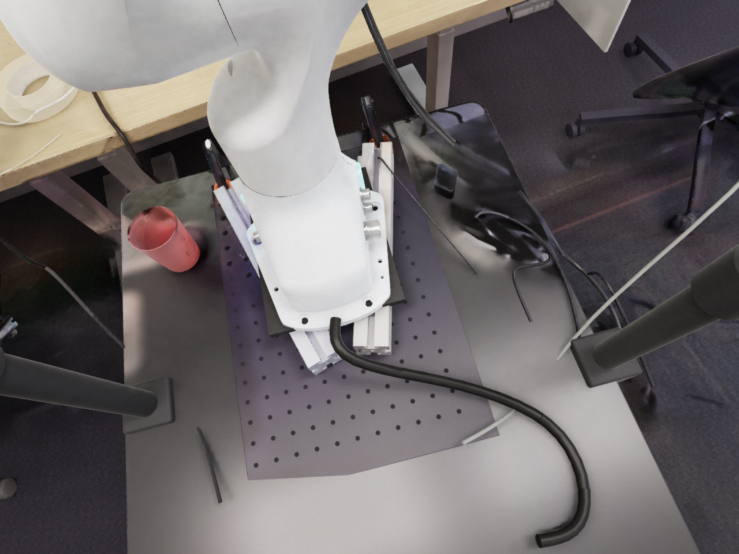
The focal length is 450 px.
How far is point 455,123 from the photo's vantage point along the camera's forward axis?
71.7cm

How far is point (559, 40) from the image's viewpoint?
1794 millimetres

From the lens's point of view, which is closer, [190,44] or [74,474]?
[190,44]

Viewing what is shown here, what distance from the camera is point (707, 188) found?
1.482 meters

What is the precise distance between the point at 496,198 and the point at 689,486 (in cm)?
105.5

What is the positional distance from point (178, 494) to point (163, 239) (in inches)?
13.59

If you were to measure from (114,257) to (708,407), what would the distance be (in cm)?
193.6

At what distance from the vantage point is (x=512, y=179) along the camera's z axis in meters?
0.665

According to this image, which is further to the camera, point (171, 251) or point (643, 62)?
point (643, 62)

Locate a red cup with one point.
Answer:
[162,238]

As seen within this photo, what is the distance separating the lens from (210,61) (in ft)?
1.004

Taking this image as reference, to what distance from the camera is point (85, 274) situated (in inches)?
62.40

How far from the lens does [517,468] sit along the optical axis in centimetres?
51.1

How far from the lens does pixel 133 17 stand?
247 millimetres

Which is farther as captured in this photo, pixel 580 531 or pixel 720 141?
pixel 720 141

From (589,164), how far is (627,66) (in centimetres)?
49.3

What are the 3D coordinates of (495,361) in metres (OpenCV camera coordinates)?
(0.159, 0.106, 0.561)

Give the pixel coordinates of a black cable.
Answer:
(113,122)

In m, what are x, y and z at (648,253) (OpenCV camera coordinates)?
(0.885, -0.074, 1.416)
